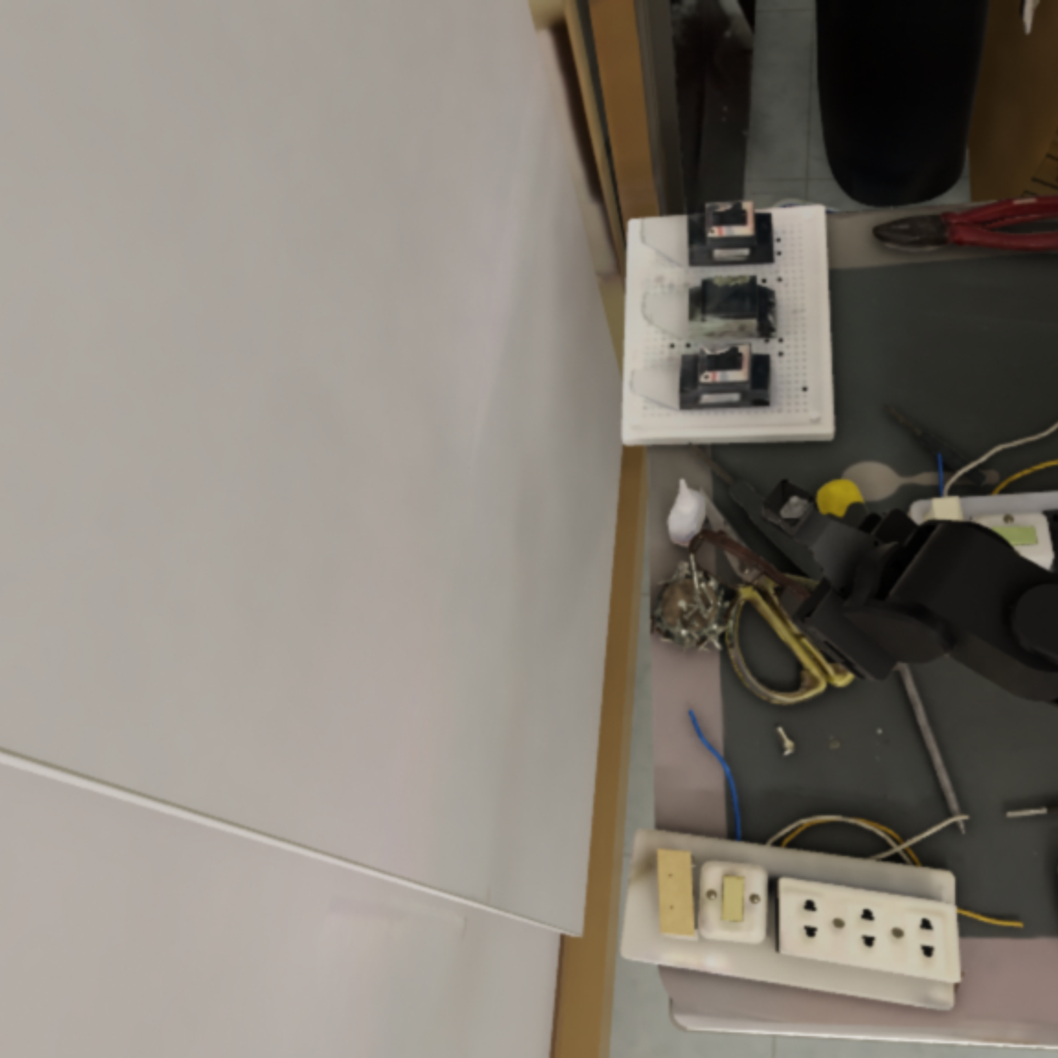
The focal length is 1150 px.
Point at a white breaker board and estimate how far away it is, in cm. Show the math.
Position in the image: (746, 335)
Edge pixels: (727, 202), (727, 442)
Size in pixels = 442 - 202 = 240 px
Physical size ~ 21.6 cm
Depth = focal length * physical size / size in pixels = 1150 * 21.6 / 240 = 103.5 cm
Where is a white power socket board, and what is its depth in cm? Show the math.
Position in the image: (904, 924)
Edge pixels: (628, 889), (958, 942)
Size in pixels = sqrt((958 - 628)**2 + (942 - 889)**2) = 334 px
Physical size ~ 23.2 cm
Depth = focal length * physical size / size in pixels = 1150 * 23.2 / 334 = 79.9 cm
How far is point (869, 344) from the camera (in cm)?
101.2
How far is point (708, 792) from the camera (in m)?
0.89
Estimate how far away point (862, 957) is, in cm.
78.0
